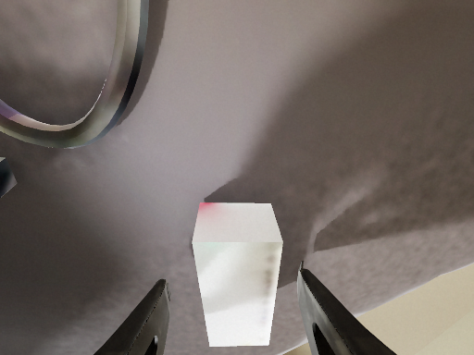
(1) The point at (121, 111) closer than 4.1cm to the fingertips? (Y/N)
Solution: N
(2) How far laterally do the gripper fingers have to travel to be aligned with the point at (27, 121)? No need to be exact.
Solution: Left: 7cm
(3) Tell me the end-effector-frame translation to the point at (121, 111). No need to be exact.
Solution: Left: 4cm, up: 7cm, forward: 1cm
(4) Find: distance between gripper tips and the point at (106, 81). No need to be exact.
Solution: 9cm
